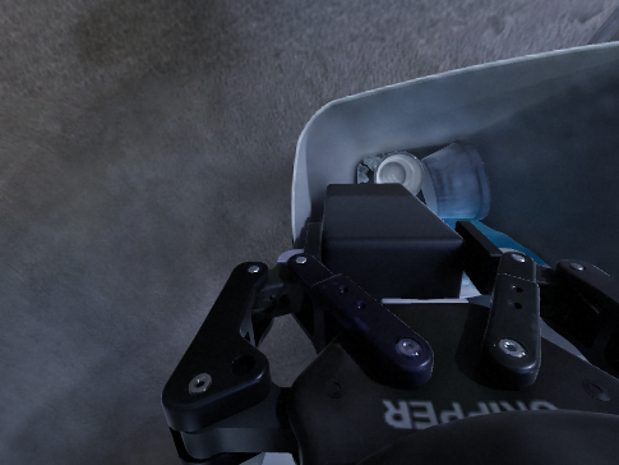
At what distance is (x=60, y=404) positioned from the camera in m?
0.712

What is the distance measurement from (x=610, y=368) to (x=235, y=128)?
1.697 ft

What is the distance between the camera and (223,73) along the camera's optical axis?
1.554 feet

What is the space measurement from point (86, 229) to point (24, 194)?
13.9 centimetres

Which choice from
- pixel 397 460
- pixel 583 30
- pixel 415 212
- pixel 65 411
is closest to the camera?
pixel 397 460

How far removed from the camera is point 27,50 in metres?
0.523

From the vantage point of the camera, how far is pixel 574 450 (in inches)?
1.31

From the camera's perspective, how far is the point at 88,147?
0.550 meters

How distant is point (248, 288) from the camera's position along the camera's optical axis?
10.4 centimetres

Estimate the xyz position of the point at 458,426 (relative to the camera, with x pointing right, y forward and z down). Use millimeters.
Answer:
(21, 40, 26)

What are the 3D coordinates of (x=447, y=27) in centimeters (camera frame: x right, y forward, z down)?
(21.9, 39.7, -32.6)

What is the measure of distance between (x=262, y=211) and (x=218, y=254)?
0.398ft

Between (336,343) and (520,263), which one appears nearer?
(336,343)

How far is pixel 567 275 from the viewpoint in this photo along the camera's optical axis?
0.330 feet

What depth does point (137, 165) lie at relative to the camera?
21.36 inches

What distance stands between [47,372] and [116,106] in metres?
0.591

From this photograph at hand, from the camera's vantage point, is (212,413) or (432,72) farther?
(432,72)
